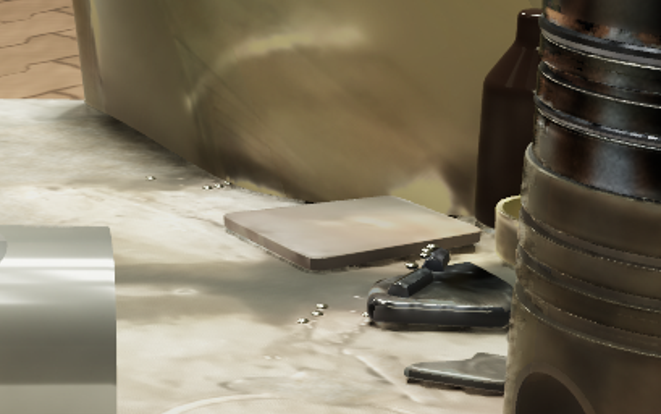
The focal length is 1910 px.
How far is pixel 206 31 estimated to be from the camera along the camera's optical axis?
993 millimetres

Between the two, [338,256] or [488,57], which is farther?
[488,57]

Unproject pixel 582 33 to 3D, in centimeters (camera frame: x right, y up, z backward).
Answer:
(6.9, 4.7, -52.3)

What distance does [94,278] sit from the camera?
471 mm

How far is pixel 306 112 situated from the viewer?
38.10 inches

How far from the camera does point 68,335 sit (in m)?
0.458

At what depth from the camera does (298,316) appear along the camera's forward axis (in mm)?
787

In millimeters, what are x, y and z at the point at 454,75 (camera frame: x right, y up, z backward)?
(63, 67, -969)

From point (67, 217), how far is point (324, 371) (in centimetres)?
23.0

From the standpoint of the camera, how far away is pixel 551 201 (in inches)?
21.22

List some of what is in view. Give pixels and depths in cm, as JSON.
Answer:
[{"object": "black bracket", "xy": [432, 282], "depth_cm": 80.5}, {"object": "flat rectangular plate", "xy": [366, 232], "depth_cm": 88.7}]

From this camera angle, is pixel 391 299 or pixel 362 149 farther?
pixel 362 149

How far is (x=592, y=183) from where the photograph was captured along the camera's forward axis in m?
0.527

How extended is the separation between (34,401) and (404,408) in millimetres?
263

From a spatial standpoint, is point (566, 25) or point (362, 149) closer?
point (566, 25)

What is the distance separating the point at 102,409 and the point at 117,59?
643mm

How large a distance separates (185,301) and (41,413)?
0.348m

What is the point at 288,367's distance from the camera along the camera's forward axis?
2.385ft
